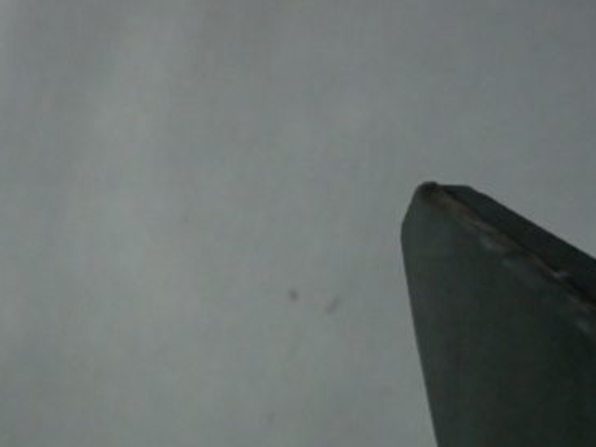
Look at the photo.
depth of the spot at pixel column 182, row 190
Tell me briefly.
29.4 cm or so.
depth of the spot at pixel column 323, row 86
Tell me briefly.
29.5 cm or so.
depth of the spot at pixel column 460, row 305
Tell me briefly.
13.4 cm or so.
